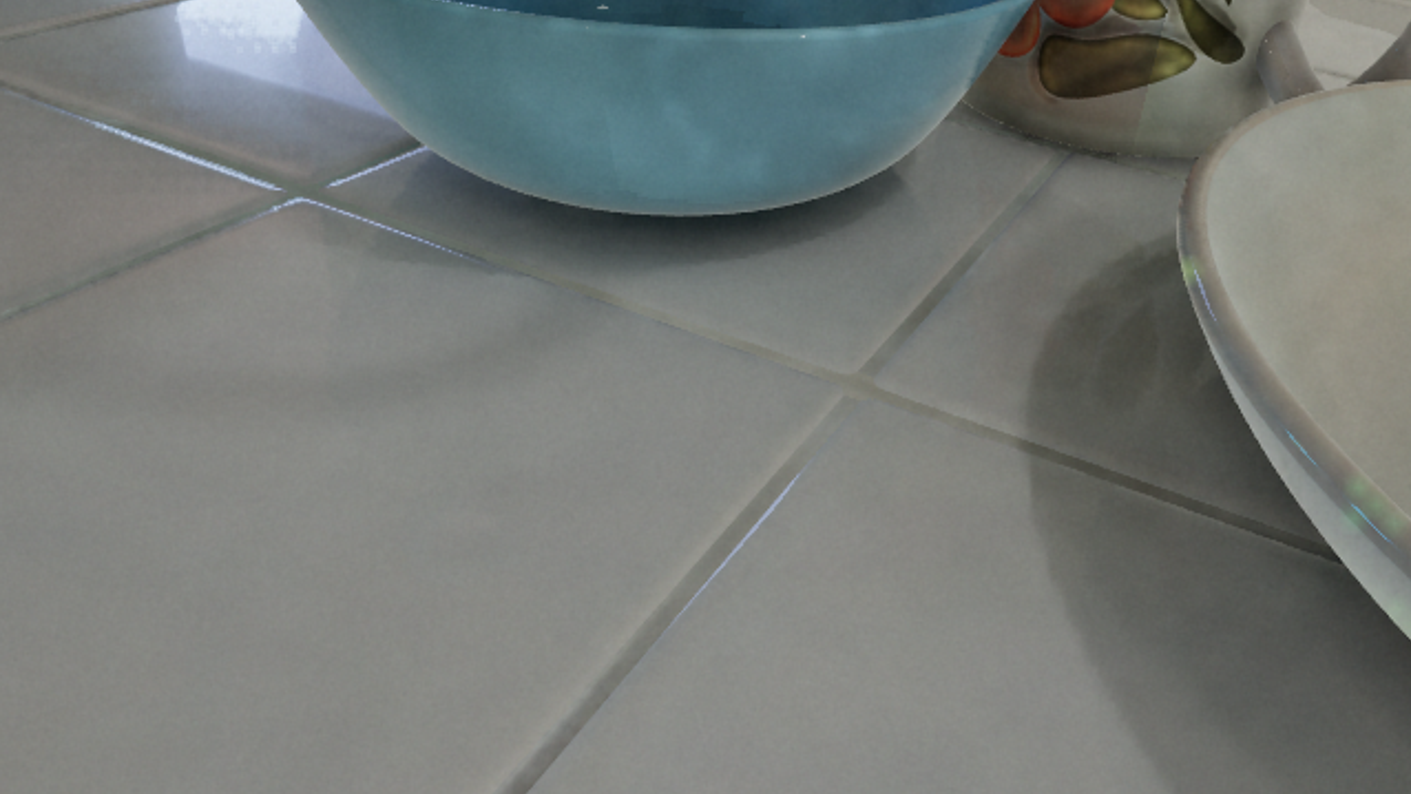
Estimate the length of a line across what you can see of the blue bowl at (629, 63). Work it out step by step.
Physical size ~ 10.8 cm
Edge pixels: (305, 13), (994, 53)
Size in the image = sqrt((994 - 305)**2 + (53 - 13)**2) = 690 px
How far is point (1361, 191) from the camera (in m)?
0.196
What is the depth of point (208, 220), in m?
0.184
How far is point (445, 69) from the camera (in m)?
0.159
